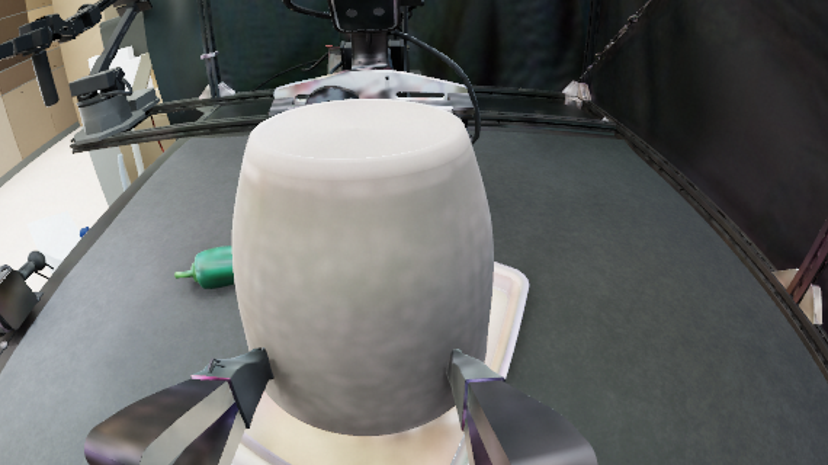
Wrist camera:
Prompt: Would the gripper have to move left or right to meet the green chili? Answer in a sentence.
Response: The green chili is positioned to the gripper's left.

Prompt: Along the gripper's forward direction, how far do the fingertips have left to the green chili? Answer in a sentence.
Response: Projected onto the approach axis, the distance from the fingertips to the green chili comes to 135 mm.

